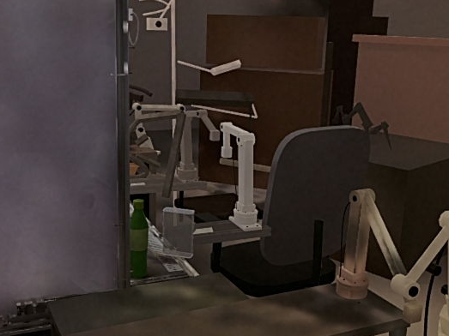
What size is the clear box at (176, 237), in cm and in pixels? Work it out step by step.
True span ≈ 15.8 cm
Edges: (176, 257), (178, 208)
Span in the image = √((178 − 176)² + (257 − 208)²) = 49 px
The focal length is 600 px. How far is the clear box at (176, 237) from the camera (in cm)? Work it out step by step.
Distance from the camera = focal length × true span / span in the image = 600 × 15.8 / 49 = 193.5 cm
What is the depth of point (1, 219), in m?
1.502
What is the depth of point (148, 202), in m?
3.452
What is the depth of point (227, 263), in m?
2.553
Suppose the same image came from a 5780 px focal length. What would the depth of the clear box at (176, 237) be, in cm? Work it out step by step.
Distance from the camera = focal length × true span / span in the image = 5780 × 15.8 / 49 = 1863.8 cm
